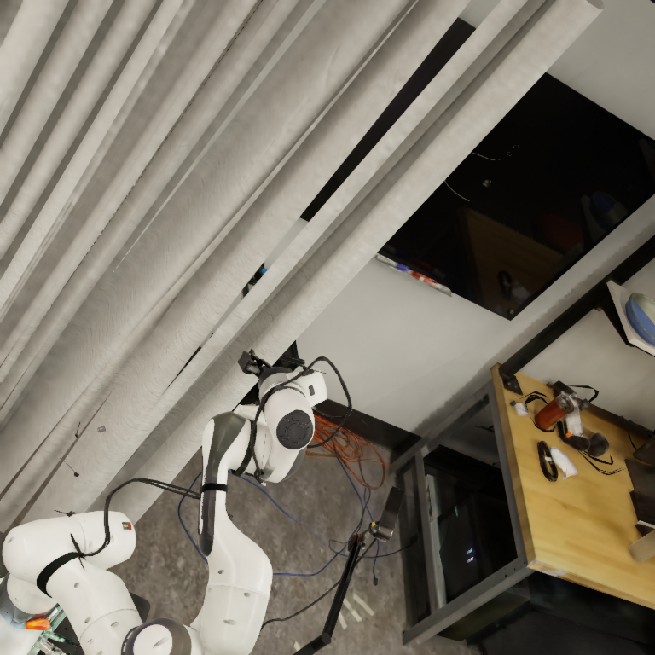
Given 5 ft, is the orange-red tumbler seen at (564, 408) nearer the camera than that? no
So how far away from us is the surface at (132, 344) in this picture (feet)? 6.8
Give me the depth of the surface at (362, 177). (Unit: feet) 5.7
